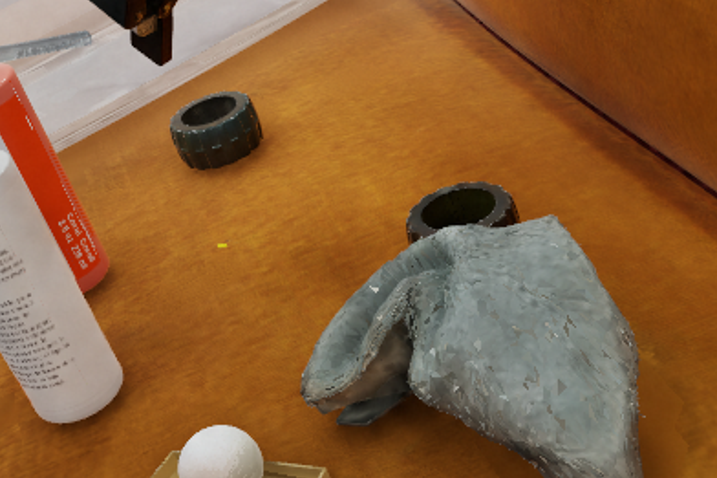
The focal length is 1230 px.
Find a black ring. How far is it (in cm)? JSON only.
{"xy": [202, 130], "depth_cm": 82.0}
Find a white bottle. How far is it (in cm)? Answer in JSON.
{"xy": [6, 264], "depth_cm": 58.5}
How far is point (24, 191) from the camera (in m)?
0.591
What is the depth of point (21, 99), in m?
0.690
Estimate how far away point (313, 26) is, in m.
1.007
